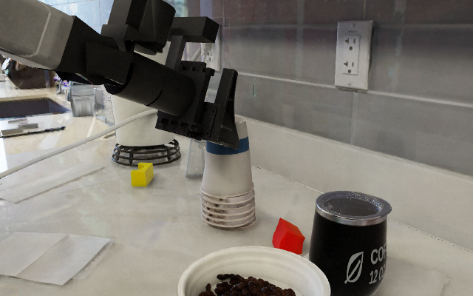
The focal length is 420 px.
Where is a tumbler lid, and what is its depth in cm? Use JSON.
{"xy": [347, 207], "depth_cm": 48.8}
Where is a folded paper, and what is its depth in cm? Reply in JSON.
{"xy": [62, 264], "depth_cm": 57.3}
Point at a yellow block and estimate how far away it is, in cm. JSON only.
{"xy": [143, 175], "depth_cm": 85.4}
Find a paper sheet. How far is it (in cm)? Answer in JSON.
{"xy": [73, 171], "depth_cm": 94.2}
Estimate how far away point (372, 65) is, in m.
0.710
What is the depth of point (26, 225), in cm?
69.3
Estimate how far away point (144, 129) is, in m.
0.971
